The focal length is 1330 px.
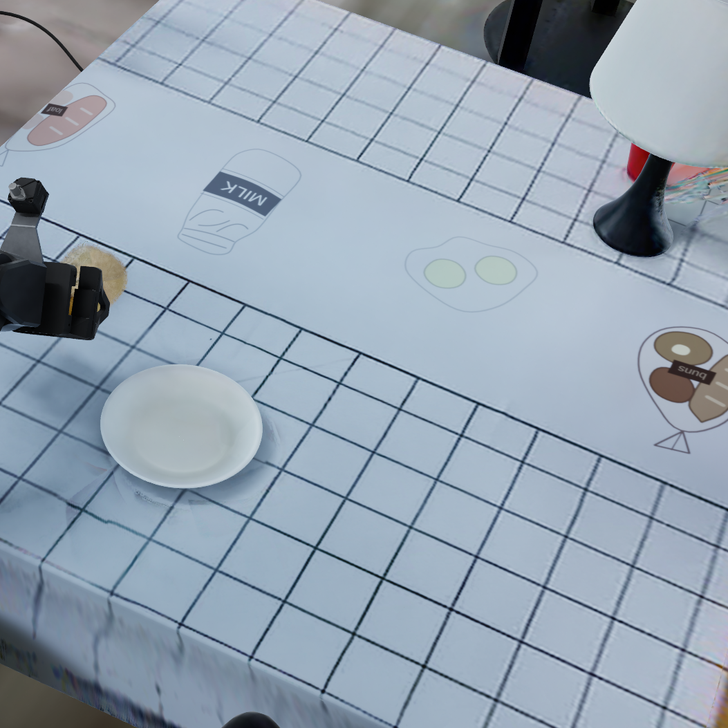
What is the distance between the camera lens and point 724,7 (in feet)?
4.378

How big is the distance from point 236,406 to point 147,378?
0.309 feet

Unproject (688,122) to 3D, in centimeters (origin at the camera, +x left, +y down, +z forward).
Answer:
(-34.2, -25.5, 140.4)

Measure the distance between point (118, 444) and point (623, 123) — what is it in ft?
2.100

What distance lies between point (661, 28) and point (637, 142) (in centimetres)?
12.3

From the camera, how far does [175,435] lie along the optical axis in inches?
51.42

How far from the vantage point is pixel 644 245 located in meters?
1.606

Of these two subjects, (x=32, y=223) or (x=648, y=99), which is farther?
(x=648, y=99)

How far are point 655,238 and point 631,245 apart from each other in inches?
1.19

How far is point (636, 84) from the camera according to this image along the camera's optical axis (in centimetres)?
142.0

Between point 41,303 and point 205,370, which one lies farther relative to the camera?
point 205,370

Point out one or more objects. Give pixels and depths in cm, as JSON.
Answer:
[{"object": "white plate", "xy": [194, 415], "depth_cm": 132.7}, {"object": "table lamp", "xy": [686, 60], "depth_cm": 137.4}]

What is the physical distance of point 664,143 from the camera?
142.4 centimetres

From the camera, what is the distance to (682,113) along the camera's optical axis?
140.1cm

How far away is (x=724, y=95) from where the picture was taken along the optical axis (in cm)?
138.3

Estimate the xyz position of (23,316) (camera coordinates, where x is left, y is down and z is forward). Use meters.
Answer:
(0.296, -0.041, 1.150)

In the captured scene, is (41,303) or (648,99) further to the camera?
(648,99)

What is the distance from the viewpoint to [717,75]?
1.371 metres
